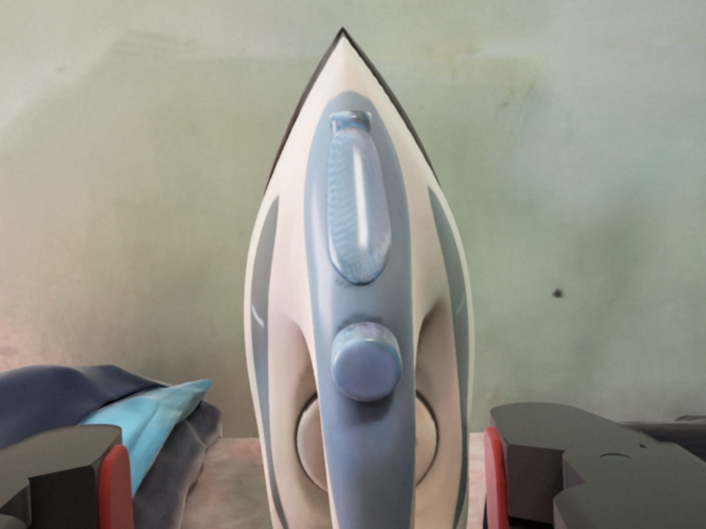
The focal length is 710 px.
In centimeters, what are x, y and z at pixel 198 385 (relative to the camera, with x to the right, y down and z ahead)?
(-10.6, 8.3, 48.4)

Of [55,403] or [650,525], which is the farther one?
[55,403]

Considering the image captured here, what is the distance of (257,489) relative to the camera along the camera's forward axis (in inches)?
17.15

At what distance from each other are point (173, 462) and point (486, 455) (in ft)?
0.920

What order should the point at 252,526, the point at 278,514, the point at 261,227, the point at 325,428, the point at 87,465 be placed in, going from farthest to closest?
the point at 252,526
the point at 278,514
the point at 261,227
the point at 325,428
the point at 87,465

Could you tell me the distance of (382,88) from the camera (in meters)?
0.295

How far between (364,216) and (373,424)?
0.064 meters

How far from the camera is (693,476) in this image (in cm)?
13.5

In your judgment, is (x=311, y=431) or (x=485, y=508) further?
(x=485, y=508)

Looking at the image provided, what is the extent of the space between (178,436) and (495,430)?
31.9 cm

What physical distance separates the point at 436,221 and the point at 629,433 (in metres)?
0.111

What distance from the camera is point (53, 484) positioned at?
6.37 inches

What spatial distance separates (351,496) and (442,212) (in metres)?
0.113

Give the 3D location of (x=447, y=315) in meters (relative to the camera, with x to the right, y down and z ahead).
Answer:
(0.037, 0.020, 0.279)

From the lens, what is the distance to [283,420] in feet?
0.952

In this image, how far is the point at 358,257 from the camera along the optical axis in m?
0.213

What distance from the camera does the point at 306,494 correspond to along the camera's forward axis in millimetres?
296

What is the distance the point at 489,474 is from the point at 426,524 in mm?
123

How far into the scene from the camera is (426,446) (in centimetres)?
28.7

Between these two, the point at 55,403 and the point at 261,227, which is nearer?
the point at 261,227

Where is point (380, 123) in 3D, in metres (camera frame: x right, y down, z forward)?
(0.009, -0.048, 0.239)

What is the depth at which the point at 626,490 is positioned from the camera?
0.423ft

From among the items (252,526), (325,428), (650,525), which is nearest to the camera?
(650,525)
